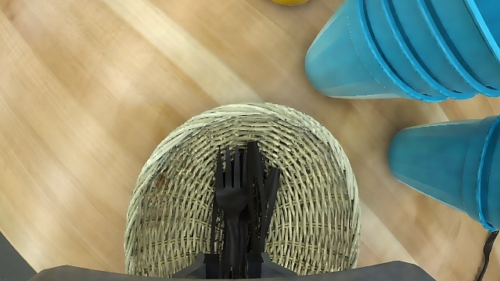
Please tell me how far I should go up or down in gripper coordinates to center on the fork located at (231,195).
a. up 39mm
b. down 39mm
a
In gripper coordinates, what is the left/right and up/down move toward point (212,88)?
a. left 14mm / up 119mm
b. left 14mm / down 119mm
a
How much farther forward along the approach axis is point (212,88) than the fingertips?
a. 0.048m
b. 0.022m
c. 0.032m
a
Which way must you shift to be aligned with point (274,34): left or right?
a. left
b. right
b
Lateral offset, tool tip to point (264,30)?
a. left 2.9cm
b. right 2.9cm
b
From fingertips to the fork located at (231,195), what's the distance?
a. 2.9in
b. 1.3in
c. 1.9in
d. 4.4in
c
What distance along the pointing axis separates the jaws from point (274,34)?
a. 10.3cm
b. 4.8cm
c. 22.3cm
b
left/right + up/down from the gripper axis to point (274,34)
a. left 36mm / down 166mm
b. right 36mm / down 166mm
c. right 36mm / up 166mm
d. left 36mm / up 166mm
c
